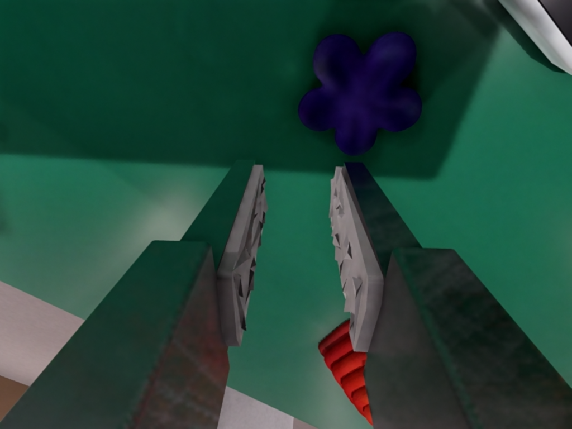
**Question:** Does pixel 294,156 or the purple flower seen at 371,105 sit farther from the camera?
(A) the purple flower seen at 371,105
(B) pixel 294,156
**Answer:** (B) pixel 294,156

**Question:** Give me the depth of pixel 324,152.
(A) 15.0 centimeters
(B) 23.6 centimeters
(C) 9.6 centimeters
**Answer:** (C) 9.6 centimeters

**Question:** Which is nearer to the camera, would you say: pixel 264,276 or pixel 309,186?
(A) pixel 309,186
(B) pixel 264,276
**Answer:** (A) pixel 309,186

